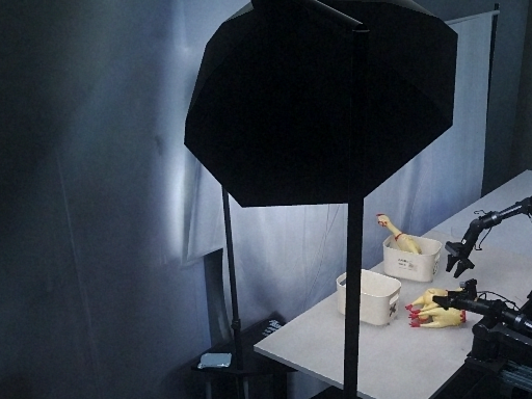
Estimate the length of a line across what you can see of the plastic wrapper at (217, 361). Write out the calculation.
Real span ≈ 11.7 cm
Edge pixels: (200, 361), (230, 361)
Span in pixels = 230 − 200 = 30 px
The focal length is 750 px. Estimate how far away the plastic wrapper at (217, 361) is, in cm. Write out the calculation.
Distance = focal length × real span / span in pixels = 750 × 11.7 / 30 = 292.5 cm
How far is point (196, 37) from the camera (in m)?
2.650
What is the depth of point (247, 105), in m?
1.825
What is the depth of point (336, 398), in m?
3.831
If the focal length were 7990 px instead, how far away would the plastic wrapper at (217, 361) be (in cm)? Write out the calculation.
Distance = focal length × real span / span in pixels = 7990 × 11.7 / 30 = 3116.1 cm
